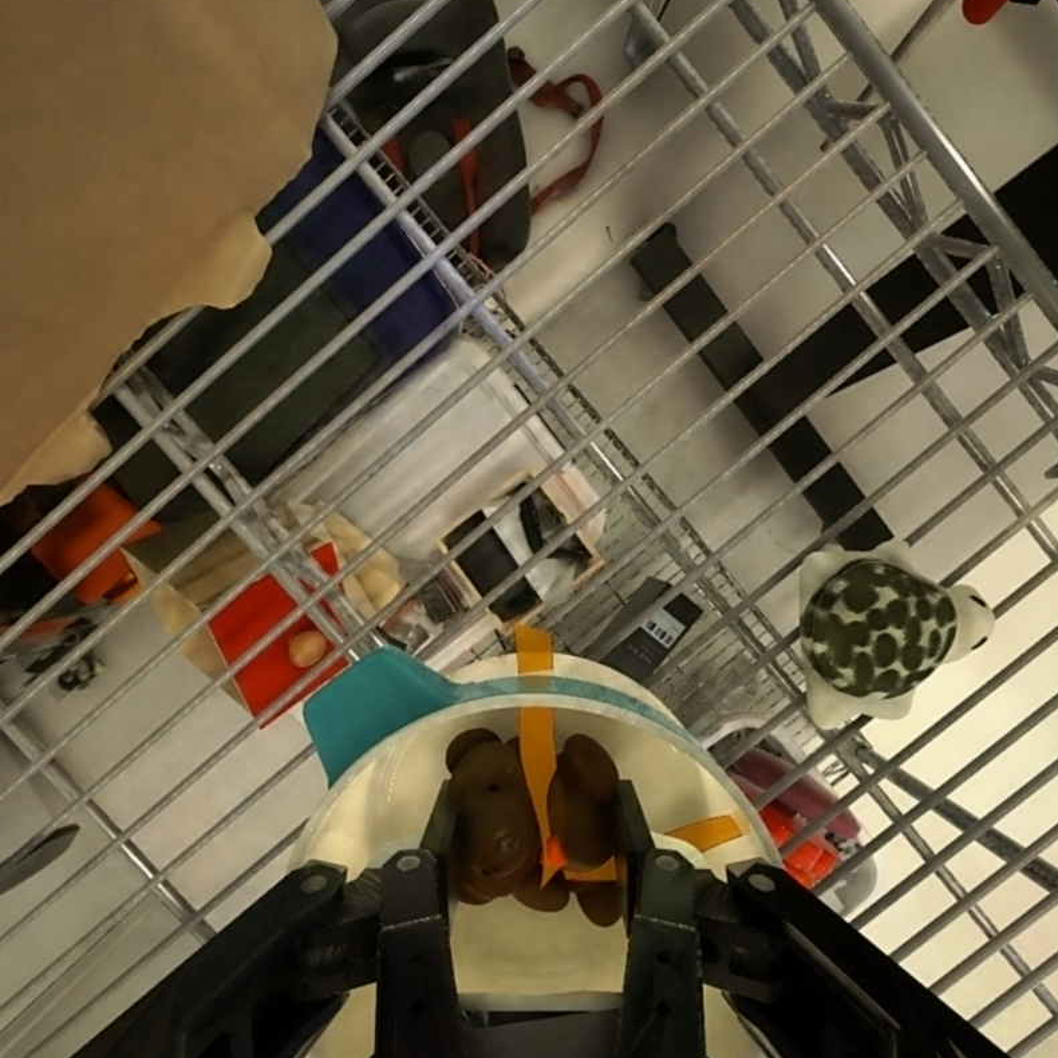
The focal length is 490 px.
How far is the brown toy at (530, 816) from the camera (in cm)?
14.2
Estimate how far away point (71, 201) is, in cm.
14.1
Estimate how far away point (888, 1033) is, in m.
0.074
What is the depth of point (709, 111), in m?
0.167
